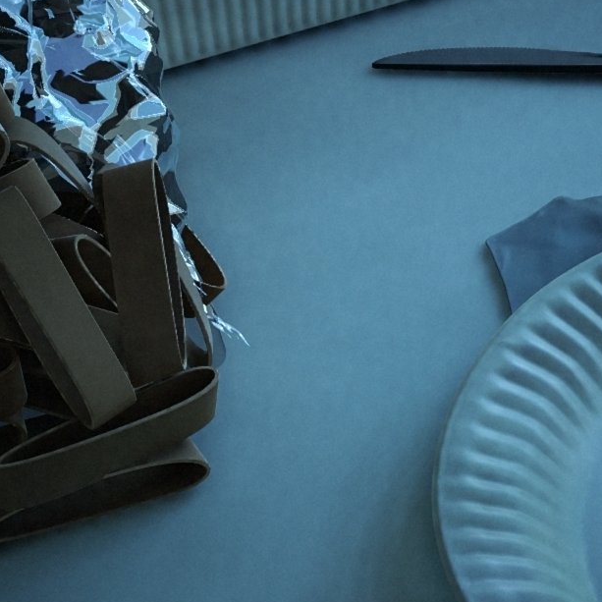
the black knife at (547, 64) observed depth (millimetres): 532
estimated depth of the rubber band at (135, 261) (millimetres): 372
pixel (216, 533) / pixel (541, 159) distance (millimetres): 185
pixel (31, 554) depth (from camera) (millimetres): 361
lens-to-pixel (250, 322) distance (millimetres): 428
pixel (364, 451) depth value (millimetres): 385
